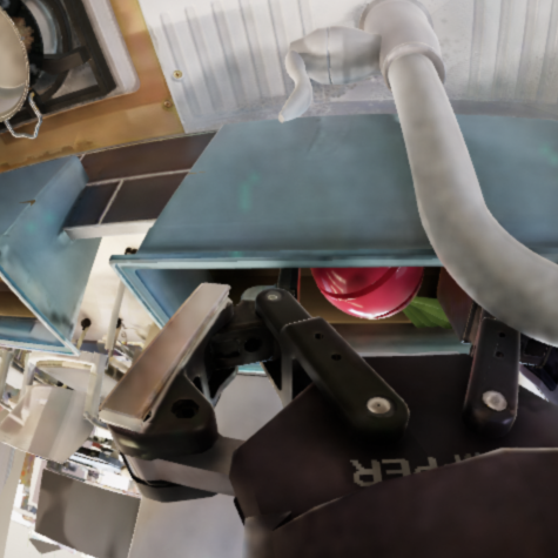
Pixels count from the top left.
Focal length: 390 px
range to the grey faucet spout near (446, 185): 9.7 centimetres.
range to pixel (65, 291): 24.1 centimetres.
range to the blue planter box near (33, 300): 20.8 centimetres.
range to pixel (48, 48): 21.0 centimetres.
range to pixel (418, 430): 7.4 centimetres.
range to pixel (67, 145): 30.6 centimetres.
